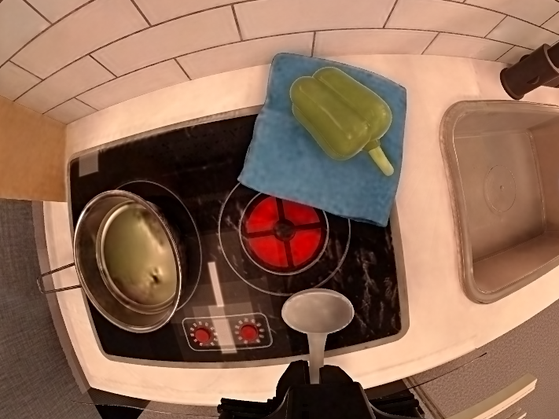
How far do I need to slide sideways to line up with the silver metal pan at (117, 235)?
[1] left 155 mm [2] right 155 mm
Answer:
1
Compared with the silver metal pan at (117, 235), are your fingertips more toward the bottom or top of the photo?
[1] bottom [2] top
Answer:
1
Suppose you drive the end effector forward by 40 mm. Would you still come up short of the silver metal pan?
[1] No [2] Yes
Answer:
1
